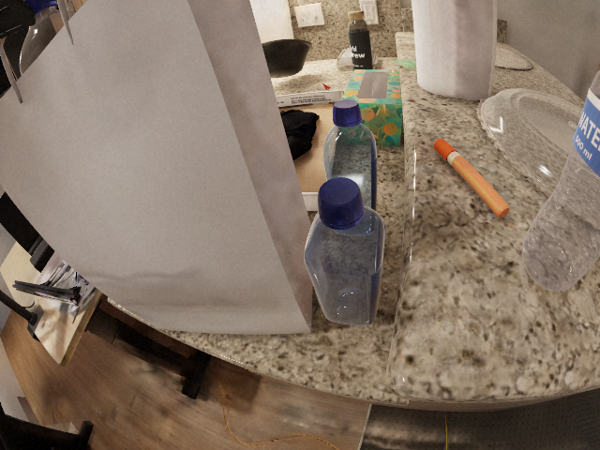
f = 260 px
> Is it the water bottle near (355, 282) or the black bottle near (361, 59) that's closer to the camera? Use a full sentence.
Looking at the water bottle near (355, 282) and the black bottle near (361, 59), what sits nearer the lens is the water bottle.
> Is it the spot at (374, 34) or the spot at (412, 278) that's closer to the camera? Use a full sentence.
Looking at the spot at (374, 34) and the spot at (412, 278), what sits nearer the lens is the spot at (412, 278).
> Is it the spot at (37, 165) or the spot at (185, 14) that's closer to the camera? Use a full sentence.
Looking at the spot at (37, 165) and the spot at (185, 14), what sits nearer the lens is the spot at (185, 14).
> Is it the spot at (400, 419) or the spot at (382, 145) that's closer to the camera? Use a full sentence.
Looking at the spot at (400, 419) and the spot at (382, 145), what sits nearer the lens is the spot at (382, 145).
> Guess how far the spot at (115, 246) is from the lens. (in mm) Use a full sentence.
The spot at (115, 246) has a depth from the camera of 174 mm.
